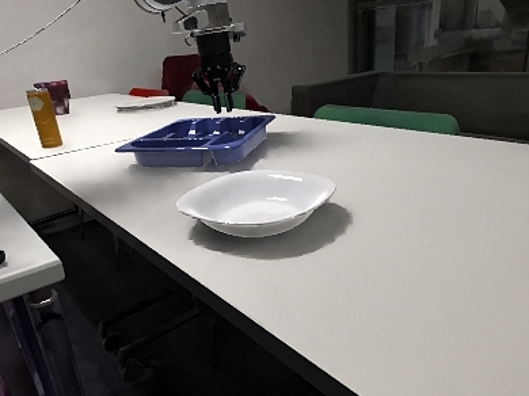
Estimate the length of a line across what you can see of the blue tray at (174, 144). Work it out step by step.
Physical size ≈ 32.4 cm
Edges: (122, 146), (263, 139)
Size in pixels = sqrt((263 - 122)^2 + (146 - 139)^2) = 141 px
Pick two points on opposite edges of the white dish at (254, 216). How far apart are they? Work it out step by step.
Physical size ≈ 20.6 cm
Edges: (176, 203), (324, 203)
Size in pixels = 324 - 176 = 148 px
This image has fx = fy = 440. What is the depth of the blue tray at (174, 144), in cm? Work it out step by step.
Distance = focal length * physical size / size in pixels = 440 * 32.4 / 141 = 101.1 cm
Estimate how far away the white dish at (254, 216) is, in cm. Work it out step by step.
Distance = focal length * physical size / size in pixels = 440 * 20.6 / 148 = 61.2 cm
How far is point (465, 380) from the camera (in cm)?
32.9
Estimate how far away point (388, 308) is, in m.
0.420
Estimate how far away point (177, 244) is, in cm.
59.4
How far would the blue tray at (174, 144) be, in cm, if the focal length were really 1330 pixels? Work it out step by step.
Distance = focal length * physical size / size in pixels = 1330 * 32.4 / 141 = 305.6 cm
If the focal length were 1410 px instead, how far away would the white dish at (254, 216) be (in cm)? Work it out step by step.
Distance = focal length * physical size / size in pixels = 1410 * 20.6 / 148 = 196.3 cm
